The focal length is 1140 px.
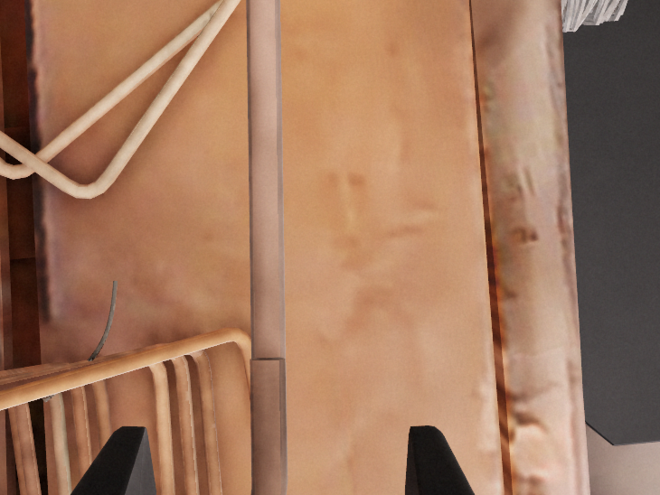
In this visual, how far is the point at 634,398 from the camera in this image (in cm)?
117.7

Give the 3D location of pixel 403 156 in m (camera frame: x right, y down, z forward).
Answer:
(0.027, -0.034, 0.420)

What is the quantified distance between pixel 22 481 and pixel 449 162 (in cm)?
19.5

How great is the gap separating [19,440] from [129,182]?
0.334 feet

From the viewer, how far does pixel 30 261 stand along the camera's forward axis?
446 millimetres

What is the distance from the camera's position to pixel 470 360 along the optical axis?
42.2 centimetres

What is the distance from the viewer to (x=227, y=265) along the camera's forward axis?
0.42 metres

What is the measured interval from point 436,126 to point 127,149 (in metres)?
0.11

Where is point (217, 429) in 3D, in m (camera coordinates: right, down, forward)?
(-0.041, 0.067, 0.422)

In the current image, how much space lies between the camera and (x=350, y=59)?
42.0 centimetres

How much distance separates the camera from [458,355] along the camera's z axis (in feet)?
1.38

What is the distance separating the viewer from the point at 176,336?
1.383 feet

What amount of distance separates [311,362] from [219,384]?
35 mm

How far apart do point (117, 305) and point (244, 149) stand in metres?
0.07

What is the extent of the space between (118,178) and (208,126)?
0.04 meters

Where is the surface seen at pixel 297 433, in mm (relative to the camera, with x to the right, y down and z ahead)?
(-12, 68, 422)

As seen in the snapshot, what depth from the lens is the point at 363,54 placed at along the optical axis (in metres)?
0.42

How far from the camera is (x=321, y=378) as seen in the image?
1.385 feet
